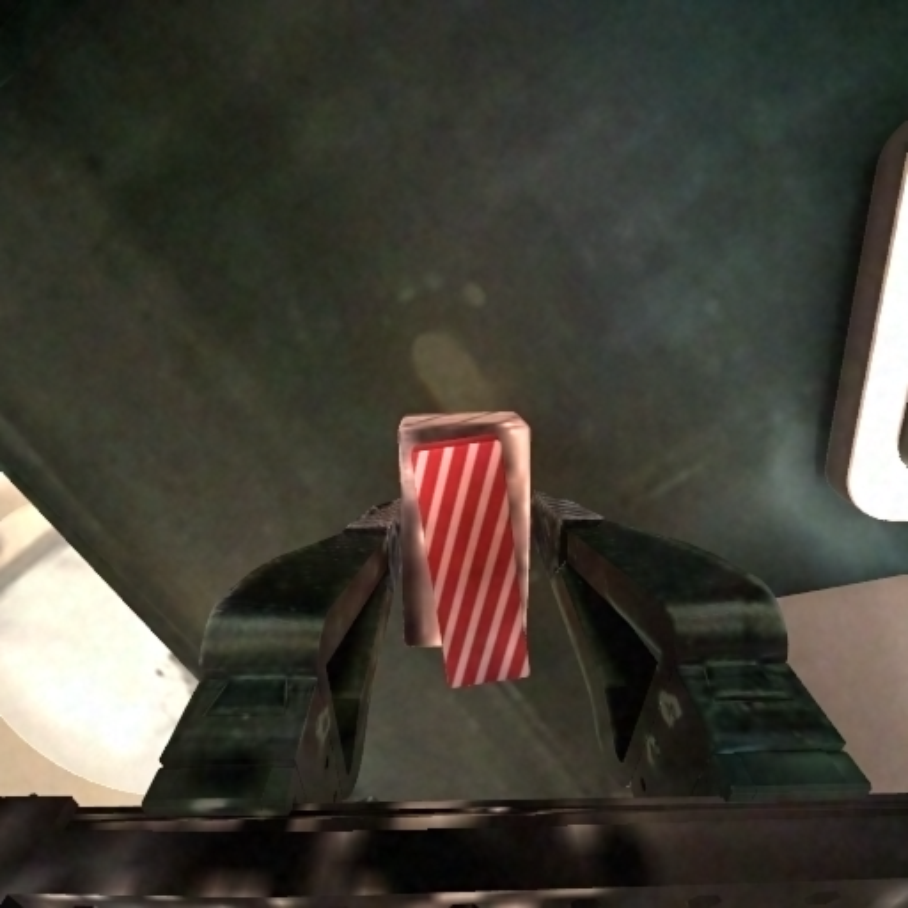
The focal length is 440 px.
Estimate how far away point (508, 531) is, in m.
0.118
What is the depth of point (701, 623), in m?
0.072
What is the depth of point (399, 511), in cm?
13.0
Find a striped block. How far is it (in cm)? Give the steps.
Pixel: (483, 579)
Endpoints: (464, 413), (464, 686)
Apparent size = 686 − 413 = 273 px
Actual size ≈ 8.0 cm
Depth = focal length × actual size / apparent size = 440 × 8.0 / 273 = 12.9 cm
